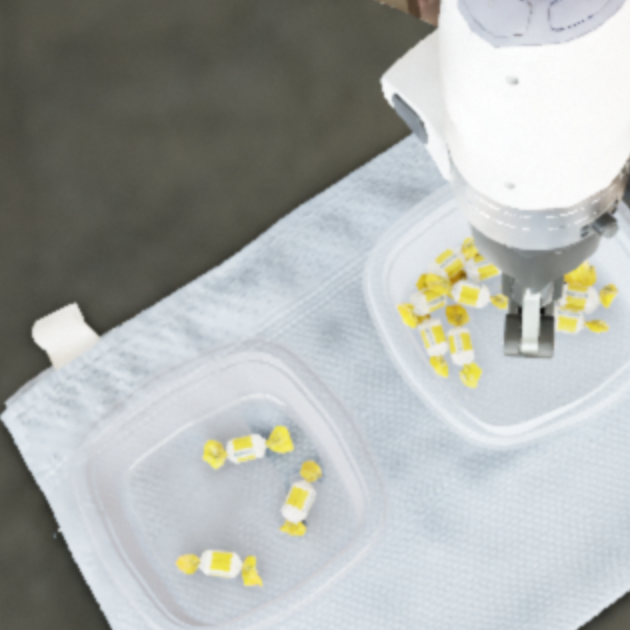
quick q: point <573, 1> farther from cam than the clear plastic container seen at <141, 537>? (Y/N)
N
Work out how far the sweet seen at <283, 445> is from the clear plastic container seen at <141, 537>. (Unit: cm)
That's roughly 10.9 cm.
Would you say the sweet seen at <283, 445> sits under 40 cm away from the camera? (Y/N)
N
